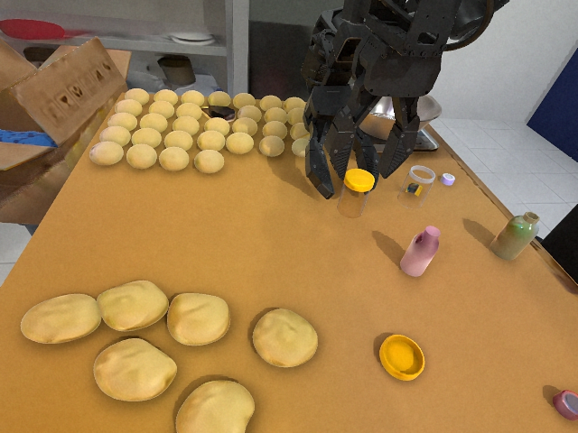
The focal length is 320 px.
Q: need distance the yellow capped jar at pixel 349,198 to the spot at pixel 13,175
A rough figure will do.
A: 66cm
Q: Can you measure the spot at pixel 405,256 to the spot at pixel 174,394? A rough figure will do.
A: 31cm
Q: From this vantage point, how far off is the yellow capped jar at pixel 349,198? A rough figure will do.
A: 47cm
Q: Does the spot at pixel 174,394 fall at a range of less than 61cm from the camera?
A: yes
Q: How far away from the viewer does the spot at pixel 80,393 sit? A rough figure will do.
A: 29cm
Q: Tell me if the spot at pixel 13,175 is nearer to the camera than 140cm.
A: yes
